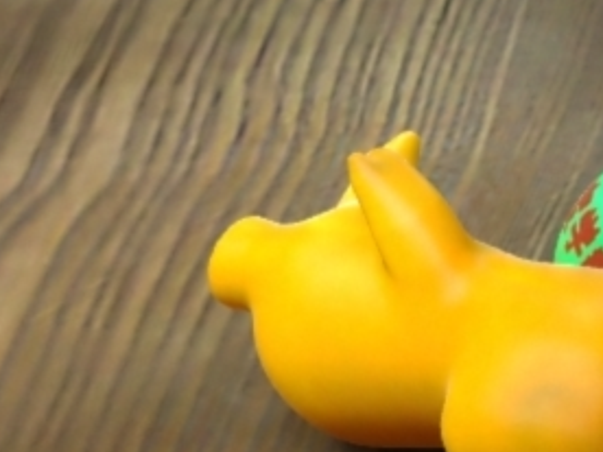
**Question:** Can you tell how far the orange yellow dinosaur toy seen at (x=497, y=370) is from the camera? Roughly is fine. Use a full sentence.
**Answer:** The estimated depth of the orange yellow dinosaur toy seen at (x=497, y=370) from the camera is 1.0 meters.

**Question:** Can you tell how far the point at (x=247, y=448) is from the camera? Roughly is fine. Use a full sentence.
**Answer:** The estimated depth of the point at (x=247, y=448) from the camera is 1.1 meters.

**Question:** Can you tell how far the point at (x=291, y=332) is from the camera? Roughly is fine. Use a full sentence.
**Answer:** The estimated depth of the point at (x=291, y=332) from the camera is 1.1 meters.

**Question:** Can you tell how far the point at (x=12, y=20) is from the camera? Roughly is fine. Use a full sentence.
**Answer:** The estimated depth of the point at (x=12, y=20) from the camera is 1.4 meters.

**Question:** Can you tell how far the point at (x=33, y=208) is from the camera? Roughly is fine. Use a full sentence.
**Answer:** The estimated depth of the point at (x=33, y=208) from the camera is 1.3 meters.

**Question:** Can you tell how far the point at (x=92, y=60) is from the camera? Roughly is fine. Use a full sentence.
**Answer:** The estimated depth of the point at (x=92, y=60) from the camera is 1.3 meters.

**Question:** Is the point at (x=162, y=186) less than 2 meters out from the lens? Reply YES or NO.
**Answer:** YES

